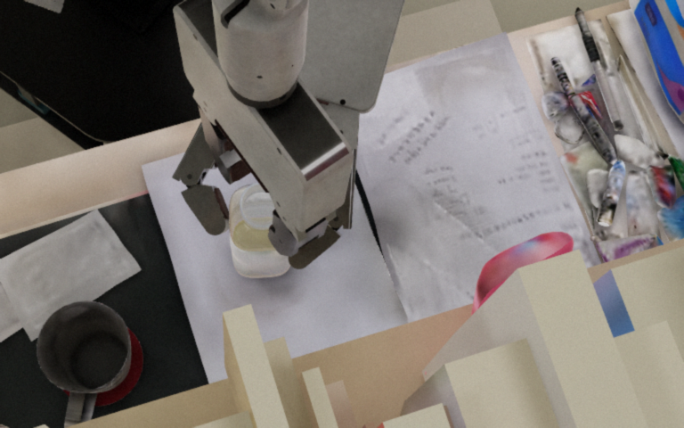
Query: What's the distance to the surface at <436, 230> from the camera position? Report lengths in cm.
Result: approx. 121.1 cm
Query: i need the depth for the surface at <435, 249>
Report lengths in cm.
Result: approx. 120.5 cm
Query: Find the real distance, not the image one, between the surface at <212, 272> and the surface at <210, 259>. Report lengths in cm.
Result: approx. 1.3 cm
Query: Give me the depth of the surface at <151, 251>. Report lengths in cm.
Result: approx. 119.0 cm
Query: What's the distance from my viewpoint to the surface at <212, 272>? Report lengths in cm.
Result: approx. 118.5 cm
